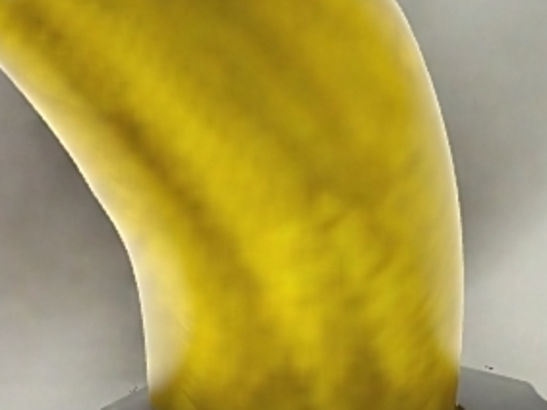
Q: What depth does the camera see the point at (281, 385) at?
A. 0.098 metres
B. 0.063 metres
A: B
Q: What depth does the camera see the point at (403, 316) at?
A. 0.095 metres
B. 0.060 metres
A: B
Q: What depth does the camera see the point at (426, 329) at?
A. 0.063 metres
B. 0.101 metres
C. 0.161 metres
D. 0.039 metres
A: A
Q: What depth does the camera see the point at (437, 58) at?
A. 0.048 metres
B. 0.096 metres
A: B
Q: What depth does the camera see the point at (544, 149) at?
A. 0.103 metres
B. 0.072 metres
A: A
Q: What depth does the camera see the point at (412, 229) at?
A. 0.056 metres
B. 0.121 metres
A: A
